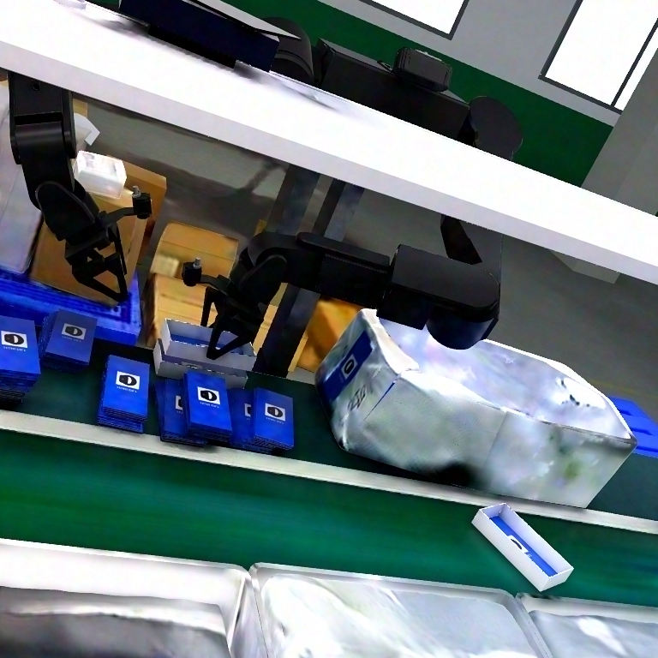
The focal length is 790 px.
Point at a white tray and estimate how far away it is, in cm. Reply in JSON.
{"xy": [247, 365], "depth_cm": 126.6}
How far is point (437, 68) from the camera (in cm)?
122.7
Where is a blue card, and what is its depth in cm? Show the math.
Pixel: (62, 342)
Edge pixels: (52, 330), (92, 340)
Size in the image = √((92 - 52)² + (340 - 330)²) = 41 px
Actual size ≈ 5.9 cm
Depth = focal length × actual size / size in the image = 790 × 5.9 / 41 = 113.7 cm
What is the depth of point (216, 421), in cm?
111.4
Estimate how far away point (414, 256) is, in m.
1.198
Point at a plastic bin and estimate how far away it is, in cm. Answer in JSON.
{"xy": [139, 580], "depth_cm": 80.2}
